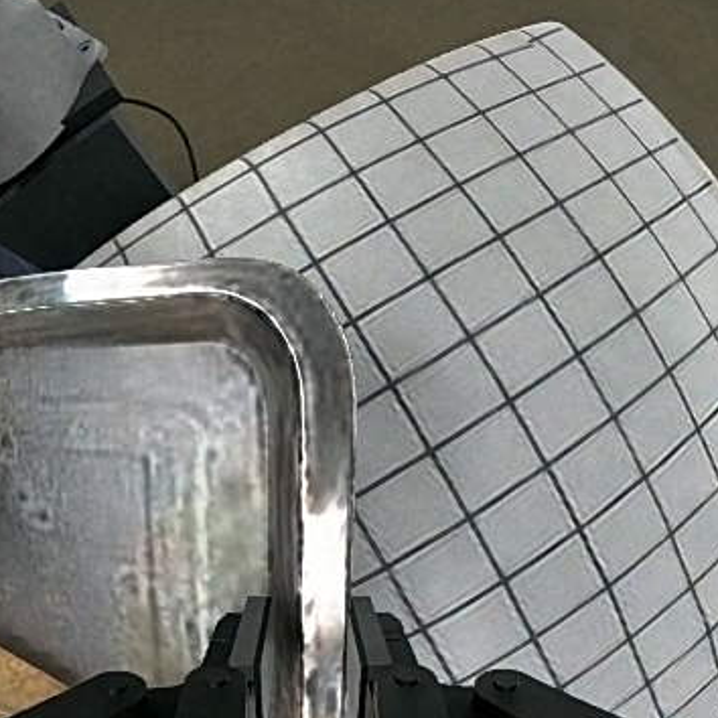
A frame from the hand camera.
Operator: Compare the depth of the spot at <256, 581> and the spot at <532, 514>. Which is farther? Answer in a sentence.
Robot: Of the spot at <256, 581> and the spot at <532, 514>, the one with the larger depth is the spot at <532, 514>.
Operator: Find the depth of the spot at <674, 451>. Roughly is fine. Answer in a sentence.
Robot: In camera coordinates, the spot at <674, 451> has a depth of 22 centimeters.
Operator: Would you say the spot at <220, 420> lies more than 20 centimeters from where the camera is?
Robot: no
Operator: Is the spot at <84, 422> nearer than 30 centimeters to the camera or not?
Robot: yes
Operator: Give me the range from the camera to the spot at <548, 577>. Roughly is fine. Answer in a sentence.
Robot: The spot at <548, 577> is at a depth of 21 centimeters.
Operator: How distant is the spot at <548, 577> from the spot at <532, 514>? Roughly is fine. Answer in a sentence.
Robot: Between the spot at <532, 514> and the spot at <548, 577>, the distance is 4 centimeters.
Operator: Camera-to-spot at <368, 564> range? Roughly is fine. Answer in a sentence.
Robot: From where the picture was taken, the spot at <368, 564> is about 22 centimeters away.
